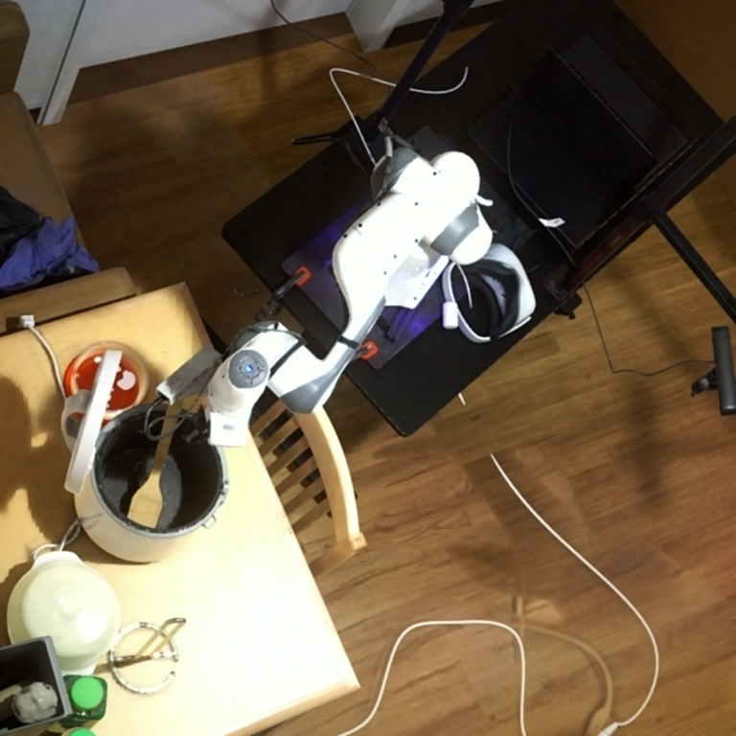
**Estimate the distance that separates the crumpled wrapper at (32, 711) and the headset at (492, 279).
[a] 3 feet
[b] 5 feet**
[b]

**Is it the crumpled wrapper at (32, 711) or the headset at (492, 279) that's closer to the camera?
[a] the crumpled wrapper
[b] the headset**
[a]

**How far is the wooden chair at (310, 425) away from the metal paper towel holder at (121, 632)?
[a] 3 feet
[b] 12 feet
[c] 6 feet
[d] 2 feet**
[d]

**Is the metal paper towel holder at (121, 632) more in the foreground than the surface at (357, 562)?
[a] Yes
[b] No**
[a]

